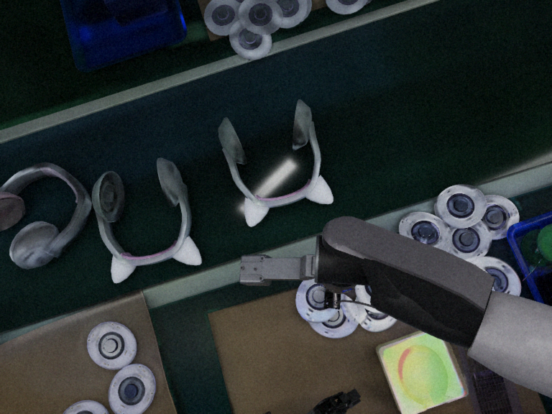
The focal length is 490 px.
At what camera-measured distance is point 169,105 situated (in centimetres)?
102.9

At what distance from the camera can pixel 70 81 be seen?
105.5 cm

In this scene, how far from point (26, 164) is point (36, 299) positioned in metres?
0.281

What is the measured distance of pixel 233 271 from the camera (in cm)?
94.5

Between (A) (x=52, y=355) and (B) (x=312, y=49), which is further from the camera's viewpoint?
(B) (x=312, y=49)

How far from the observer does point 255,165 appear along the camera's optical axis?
98.9 cm

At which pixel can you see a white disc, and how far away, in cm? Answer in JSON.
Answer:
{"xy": [140, 382], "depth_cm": 90.9}

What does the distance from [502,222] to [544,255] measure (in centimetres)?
10.3

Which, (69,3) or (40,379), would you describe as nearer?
(40,379)

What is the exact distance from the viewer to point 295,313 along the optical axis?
920 millimetres

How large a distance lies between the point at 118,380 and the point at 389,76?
791 mm

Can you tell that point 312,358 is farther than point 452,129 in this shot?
No

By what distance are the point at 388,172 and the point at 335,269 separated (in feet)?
1.445

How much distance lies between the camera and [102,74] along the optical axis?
1.052 metres

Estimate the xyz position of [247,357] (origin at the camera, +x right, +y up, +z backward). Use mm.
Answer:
(-52, -278, -911)

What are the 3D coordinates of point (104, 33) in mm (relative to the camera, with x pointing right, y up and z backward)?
(-371, 376, -1067)

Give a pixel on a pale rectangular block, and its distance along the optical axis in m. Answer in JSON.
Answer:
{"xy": [425, 368], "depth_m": 0.866}

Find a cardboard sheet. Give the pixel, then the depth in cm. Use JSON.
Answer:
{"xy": [55, 353], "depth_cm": 93.6}

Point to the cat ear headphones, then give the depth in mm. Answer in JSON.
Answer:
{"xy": [230, 149], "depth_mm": 925}

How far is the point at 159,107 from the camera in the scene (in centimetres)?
103.0

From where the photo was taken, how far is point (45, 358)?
935 millimetres
